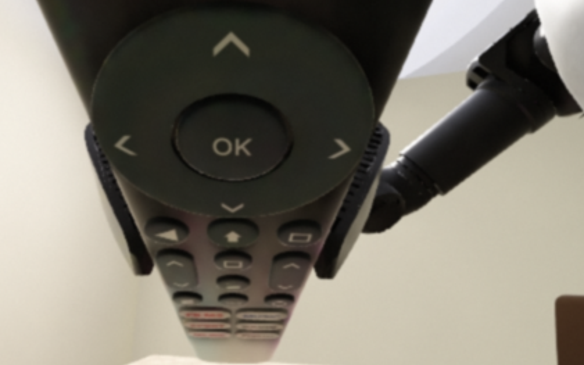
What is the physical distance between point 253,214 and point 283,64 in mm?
27

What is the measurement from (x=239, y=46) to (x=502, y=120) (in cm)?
51.8

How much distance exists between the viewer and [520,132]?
0.48 metres

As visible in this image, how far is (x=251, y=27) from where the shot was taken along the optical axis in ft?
0.09

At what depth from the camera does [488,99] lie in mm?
477

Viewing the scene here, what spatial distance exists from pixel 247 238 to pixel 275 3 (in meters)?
0.04

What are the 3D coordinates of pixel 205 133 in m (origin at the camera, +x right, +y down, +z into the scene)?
(-0.011, -0.006, 0.037)

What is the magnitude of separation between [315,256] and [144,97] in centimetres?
5.0

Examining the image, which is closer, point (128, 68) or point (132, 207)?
point (128, 68)

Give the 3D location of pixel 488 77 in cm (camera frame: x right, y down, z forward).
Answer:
(26.3, -15.2, 49.7)

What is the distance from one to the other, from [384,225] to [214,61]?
47.7 centimetres

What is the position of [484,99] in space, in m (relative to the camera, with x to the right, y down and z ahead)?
(0.247, -0.116, 0.480)

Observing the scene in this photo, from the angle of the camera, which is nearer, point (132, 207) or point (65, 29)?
point (65, 29)

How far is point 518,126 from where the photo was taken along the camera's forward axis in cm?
47.2

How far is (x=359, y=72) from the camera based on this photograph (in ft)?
0.11

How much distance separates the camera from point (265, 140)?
1.53 inches

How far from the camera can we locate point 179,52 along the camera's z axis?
2.8cm

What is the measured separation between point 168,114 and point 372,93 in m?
0.02

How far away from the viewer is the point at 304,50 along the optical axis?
3.0 centimetres

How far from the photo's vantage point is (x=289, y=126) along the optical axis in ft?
0.13
